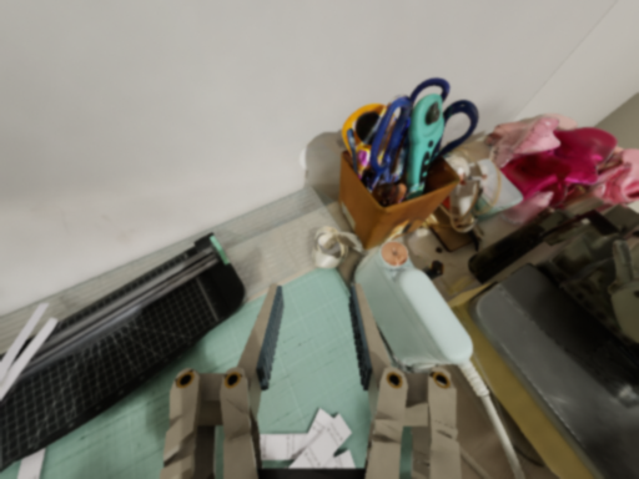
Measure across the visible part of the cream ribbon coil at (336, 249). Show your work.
Physical size ≈ 5.9 cm
Endpoints: (336, 231), (336, 265)
Apparent size = 265 - 231 = 34 px
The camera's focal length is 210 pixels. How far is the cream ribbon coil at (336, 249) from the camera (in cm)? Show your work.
Distance from the camera = focal length * physical size / apparent size = 210 * 5.9 / 34 = 36.4 cm
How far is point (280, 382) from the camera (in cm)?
28.7
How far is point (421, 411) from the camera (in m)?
0.084
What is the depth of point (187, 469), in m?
0.061
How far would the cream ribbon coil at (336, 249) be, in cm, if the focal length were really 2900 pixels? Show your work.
Distance from the camera = focal length * physical size / apparent size = 2900 * 5.9 / 34 = 503.2 cm
